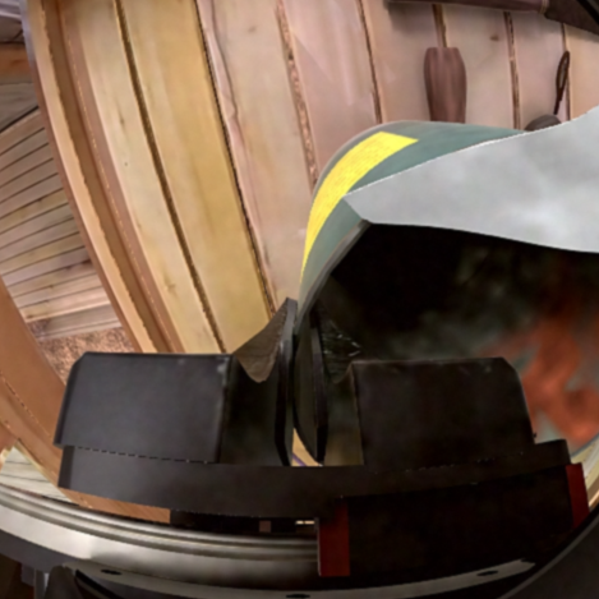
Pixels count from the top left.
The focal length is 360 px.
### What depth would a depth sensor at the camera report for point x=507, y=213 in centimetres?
Close to 8.1 cm.

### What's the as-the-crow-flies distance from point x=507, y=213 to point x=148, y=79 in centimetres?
Close to 36.7 cm.

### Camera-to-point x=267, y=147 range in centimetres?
It's about 34.8 cm away.

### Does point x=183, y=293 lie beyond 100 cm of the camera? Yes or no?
no

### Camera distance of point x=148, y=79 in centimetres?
Depth: 30.4 cm.

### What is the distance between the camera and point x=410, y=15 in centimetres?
Roughly 27.2 cm.

